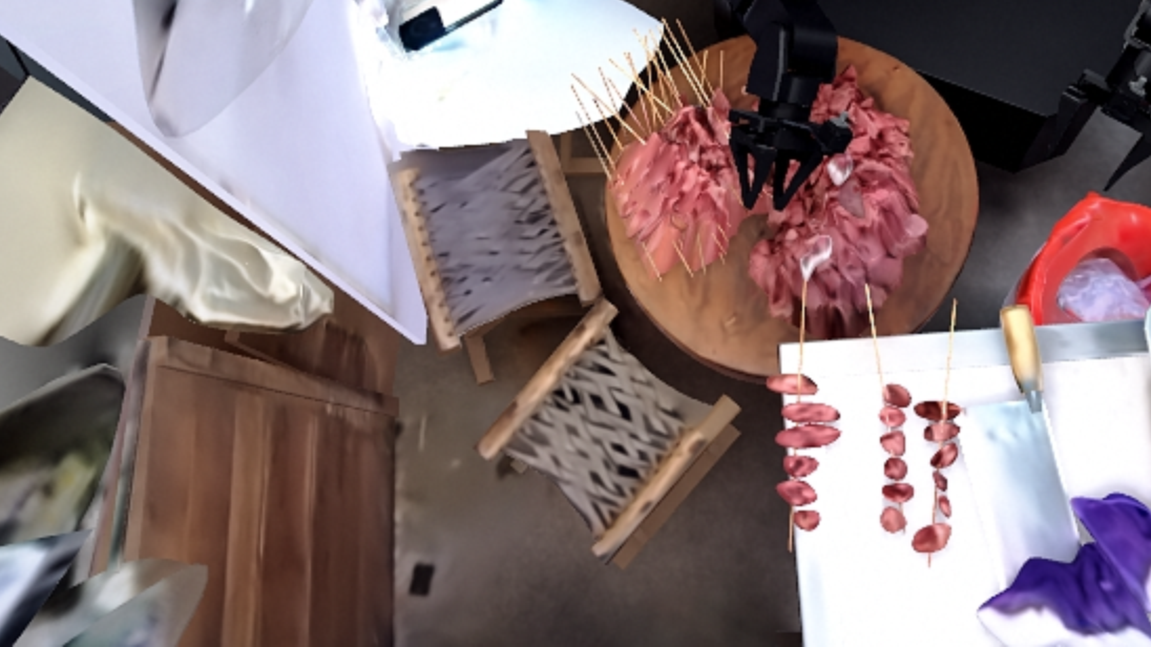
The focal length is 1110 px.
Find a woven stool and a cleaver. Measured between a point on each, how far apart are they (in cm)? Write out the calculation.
Woven stool: at (469, 246), depth ≈ 160.3 cm
Cleaver: at (1028, 452), depth ≈ 117.1 cm
Gap in the image plane ≈ 68.9 cm
Depth gap = 160.3 − 117.1 = 43.2 cm
Straight-line distance = √(gap in the image plane² + depth gap²) = √(68.9² + 43.2²) = 81.3 cm
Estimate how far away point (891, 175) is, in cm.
141.8
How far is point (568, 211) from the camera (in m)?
1.597
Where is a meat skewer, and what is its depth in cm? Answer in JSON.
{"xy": [797, 437], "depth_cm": 119.2}
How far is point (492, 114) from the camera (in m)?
1.646
